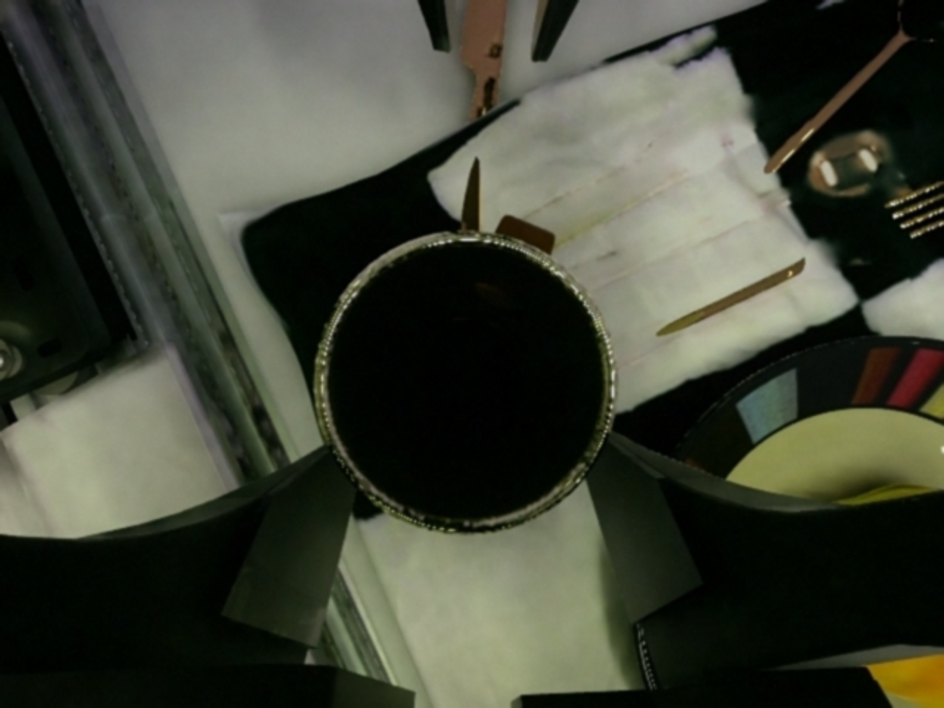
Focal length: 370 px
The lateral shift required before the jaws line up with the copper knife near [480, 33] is 11 millimeters right.
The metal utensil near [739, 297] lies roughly 145 millimeters from the fingertips.
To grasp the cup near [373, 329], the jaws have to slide left.
